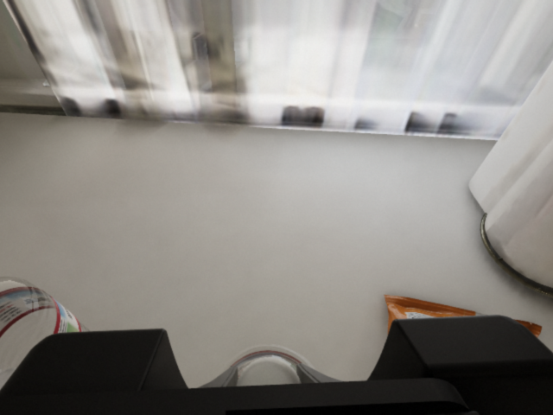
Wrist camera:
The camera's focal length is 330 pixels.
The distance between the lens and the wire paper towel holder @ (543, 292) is 36.9 cm.
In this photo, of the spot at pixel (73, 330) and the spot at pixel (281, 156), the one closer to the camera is the spot at pixel (73, 330).
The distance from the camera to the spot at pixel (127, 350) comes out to 4.6 cm.
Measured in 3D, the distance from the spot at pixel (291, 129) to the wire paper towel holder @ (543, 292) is 39.2 cm.
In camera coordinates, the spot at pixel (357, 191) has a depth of 47.3 cm.
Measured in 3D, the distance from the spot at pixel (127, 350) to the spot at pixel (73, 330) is 22.8 cm.
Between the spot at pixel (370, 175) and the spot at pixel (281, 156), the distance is 13.7 cm.
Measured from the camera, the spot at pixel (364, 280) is 38.6 cm away.
